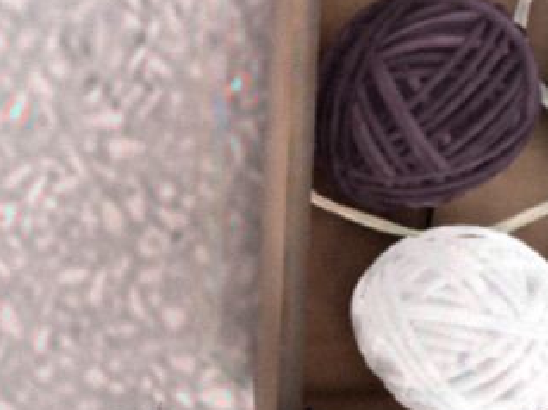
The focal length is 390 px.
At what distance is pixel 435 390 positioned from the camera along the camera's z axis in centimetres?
11.7

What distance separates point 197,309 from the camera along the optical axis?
0.570ft

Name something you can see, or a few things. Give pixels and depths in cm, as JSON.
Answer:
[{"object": "small purple yarn ball", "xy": [474, 93], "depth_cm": 11.2}, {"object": "white yarn ball", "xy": [500, 343], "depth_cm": 11.3}]

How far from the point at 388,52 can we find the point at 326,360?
0.129 metres

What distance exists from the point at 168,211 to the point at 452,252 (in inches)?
4.52

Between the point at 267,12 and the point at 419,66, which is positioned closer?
the point at 419,66

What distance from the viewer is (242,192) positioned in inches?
6.96

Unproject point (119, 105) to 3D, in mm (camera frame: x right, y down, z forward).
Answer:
(-72, -44, 173)

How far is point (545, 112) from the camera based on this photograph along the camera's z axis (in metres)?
0.186

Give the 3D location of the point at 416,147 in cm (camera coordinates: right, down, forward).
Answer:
(3.8, -1.5, 11.5)

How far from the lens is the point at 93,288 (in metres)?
0.170

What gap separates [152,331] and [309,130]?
0.139m

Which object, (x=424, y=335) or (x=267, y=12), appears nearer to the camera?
(x=424, y=335)

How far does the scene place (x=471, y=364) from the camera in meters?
0.112

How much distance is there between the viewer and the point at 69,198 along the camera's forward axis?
0.556ft

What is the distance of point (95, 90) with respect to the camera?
0.172 m

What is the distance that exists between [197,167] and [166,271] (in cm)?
5.0
